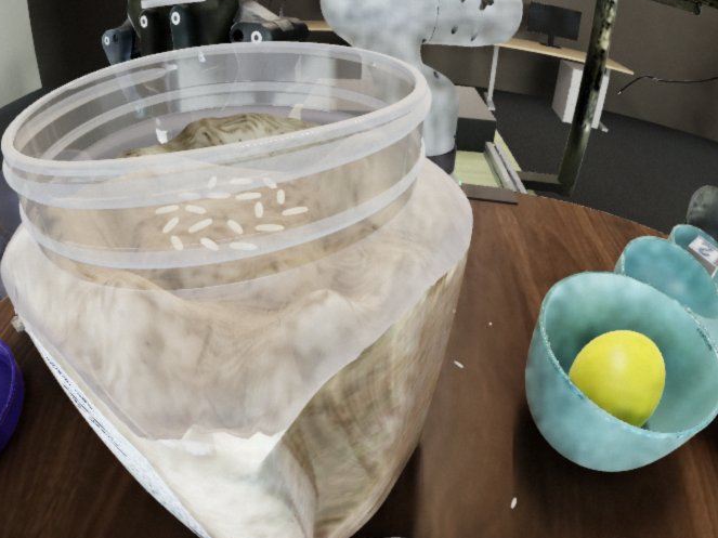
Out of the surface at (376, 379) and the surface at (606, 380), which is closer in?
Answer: the surface at (376, 379)
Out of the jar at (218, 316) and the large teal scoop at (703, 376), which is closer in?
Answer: the jar
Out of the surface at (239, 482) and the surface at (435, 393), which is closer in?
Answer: the surface at (239, 482)
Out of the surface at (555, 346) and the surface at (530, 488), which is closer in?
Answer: the surface at (530, 488)
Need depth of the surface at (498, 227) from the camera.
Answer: about 31.5 cm
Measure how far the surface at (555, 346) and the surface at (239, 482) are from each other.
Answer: about 18.5 cm
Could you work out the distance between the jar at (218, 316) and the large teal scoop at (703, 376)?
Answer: about 20.1 cm
